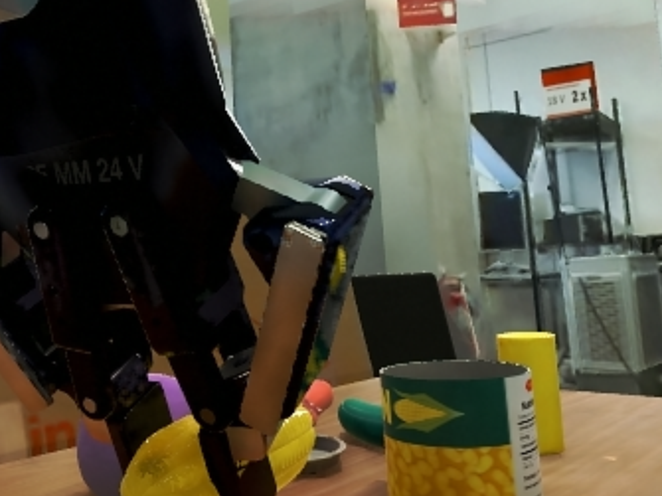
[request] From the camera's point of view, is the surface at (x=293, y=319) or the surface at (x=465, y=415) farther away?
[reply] The surface at (x=465, y=415).
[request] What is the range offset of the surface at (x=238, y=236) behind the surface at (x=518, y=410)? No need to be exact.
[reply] 0.34 metres.
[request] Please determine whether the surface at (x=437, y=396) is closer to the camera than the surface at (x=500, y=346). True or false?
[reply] True.
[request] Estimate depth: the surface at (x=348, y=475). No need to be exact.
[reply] 0.41 metres.
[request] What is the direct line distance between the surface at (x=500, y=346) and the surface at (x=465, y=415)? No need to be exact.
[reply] 0.12 metres.
